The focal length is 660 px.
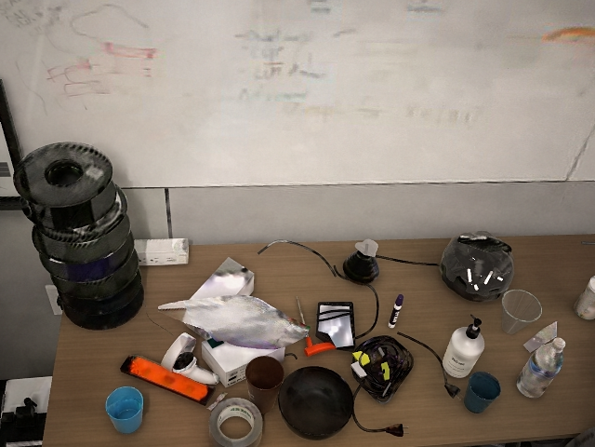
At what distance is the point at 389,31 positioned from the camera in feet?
4.635

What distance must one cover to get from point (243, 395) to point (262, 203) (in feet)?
1.682

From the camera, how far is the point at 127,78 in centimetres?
142.9

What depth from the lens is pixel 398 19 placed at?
1394 millimetres

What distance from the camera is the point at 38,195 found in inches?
52.15

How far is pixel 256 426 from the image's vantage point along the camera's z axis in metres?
1.408

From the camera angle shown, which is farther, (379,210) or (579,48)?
(379,210)

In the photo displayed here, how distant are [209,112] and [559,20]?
31.57 inches

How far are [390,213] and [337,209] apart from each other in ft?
0.511

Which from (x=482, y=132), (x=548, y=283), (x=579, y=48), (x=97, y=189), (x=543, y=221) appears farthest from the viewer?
(x=543, y=221)

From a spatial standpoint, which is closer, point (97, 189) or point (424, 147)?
point (97, 189)

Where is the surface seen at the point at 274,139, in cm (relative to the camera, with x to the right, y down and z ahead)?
(-5.5, -20.5, 159.8)

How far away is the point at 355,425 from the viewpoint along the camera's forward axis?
1481 mm

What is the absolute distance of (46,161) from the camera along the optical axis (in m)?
1.392

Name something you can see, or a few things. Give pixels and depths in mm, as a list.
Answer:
- filament spool (130,307): 1643 mm
- black bowl (312,415): 1484 mm
- white plastic bag (252,332): 1534 mm

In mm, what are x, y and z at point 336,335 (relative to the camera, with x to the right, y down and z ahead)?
(94, 273, 1605)

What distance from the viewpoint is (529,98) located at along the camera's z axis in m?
1.590

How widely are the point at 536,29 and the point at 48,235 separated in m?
1.135
